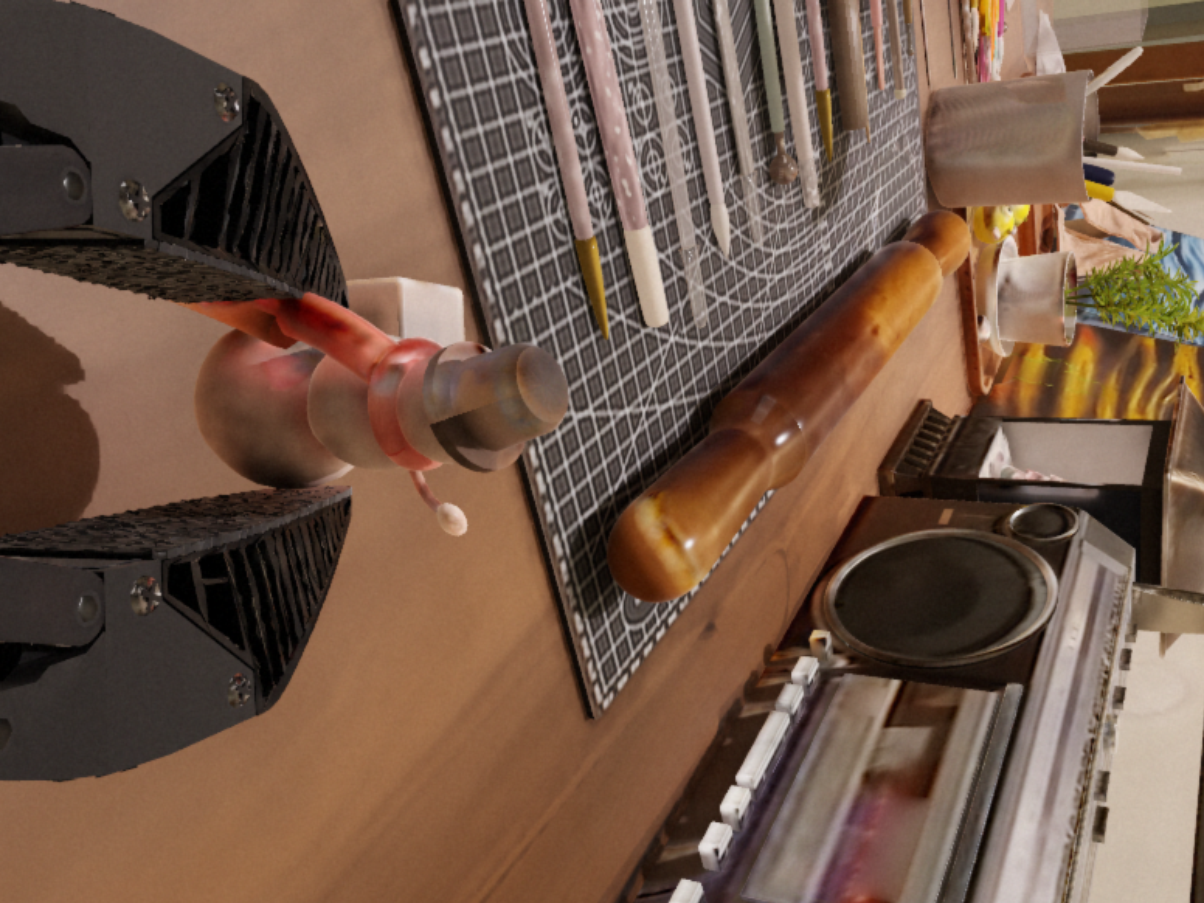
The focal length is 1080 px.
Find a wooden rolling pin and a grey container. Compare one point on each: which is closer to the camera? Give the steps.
Wooden rolling pin: at (857, 314), depth ≈ 48.8 cm
Grey container: at (1032, 120), depth ≈ 66.3 cm
Compare the depths: 48.8 < 66.3
Closer: wooden rolling pin
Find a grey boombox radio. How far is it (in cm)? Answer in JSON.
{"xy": [888, 871], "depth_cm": 38.5}
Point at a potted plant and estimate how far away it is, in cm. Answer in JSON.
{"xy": [1021, 292], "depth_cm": 81.0}
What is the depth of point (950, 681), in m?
0.47
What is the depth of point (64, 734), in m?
0.11
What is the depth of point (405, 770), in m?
0.28
